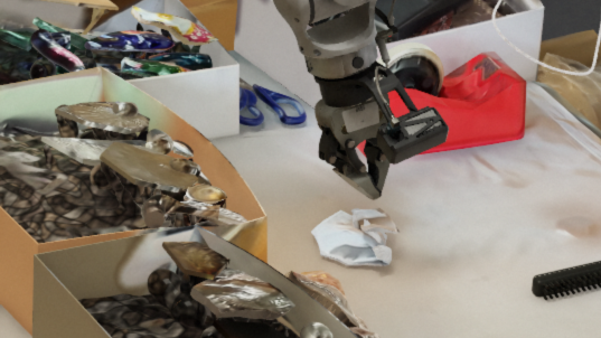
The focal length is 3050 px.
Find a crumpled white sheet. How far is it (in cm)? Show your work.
Location: (351, 231)
Edge pixels: (313, 235), (387, 237)
Span in the image = sqrt((387 - 313)^2 + (237 - 235)^2) = 74 px
Real span ≈ 7.8 cm
Distance = focal length * real span / span in the image = 3050 * 7.8 / 74 = 321.5 cm
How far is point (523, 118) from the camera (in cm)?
346.5
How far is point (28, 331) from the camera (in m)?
3.029
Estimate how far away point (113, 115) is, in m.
3.198
